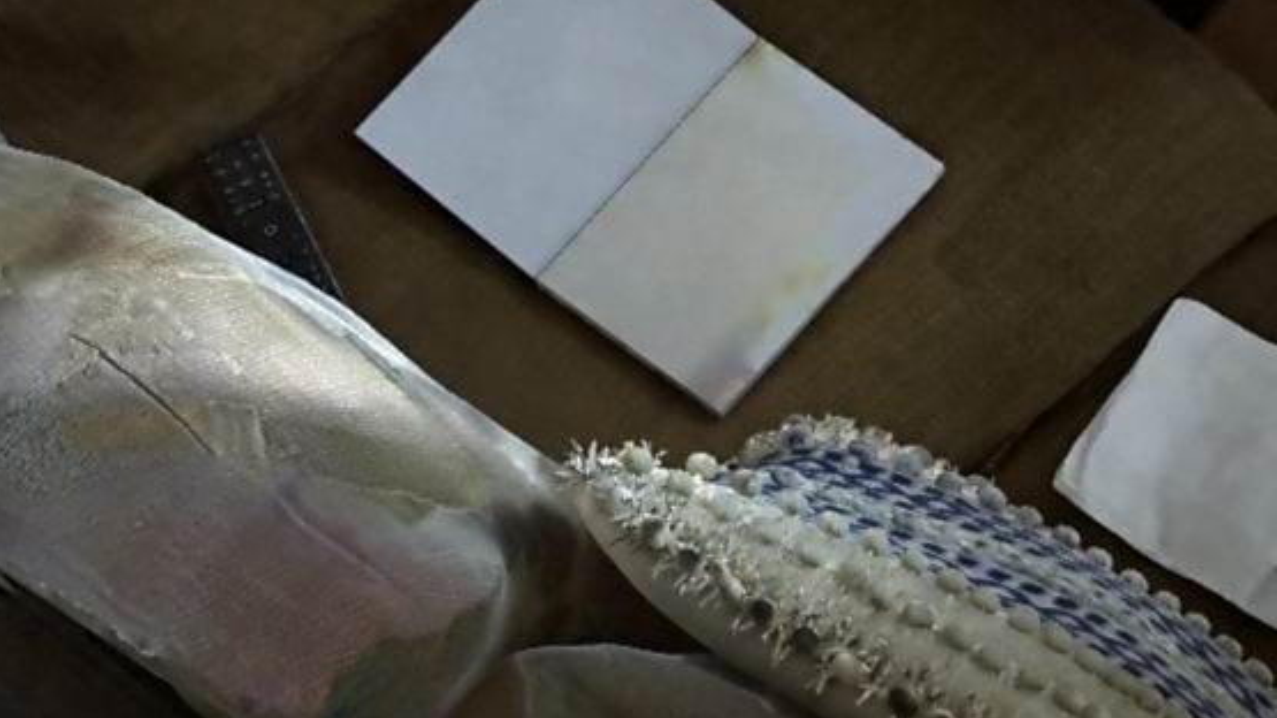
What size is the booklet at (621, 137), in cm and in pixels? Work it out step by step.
Actual size ≈ 31.0 cm
Opposite edges: (461, 18), (832, 294)
Apparent size = √((832 − 461)² + (294 − 18)²) = 462 px
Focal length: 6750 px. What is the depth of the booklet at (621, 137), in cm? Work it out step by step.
Depth = focal length × actual size ÷ apparent size = 6750 × 31.0 ÷ 462 = 452.9 cm
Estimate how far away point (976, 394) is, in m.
4.31
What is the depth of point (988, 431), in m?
4.30
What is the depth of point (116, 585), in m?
3.80
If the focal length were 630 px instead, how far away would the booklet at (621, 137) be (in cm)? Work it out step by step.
Depth = focal length × actual size ÷ apparent size = 630 × 31.0 ÷ 462 = 42.3 cm
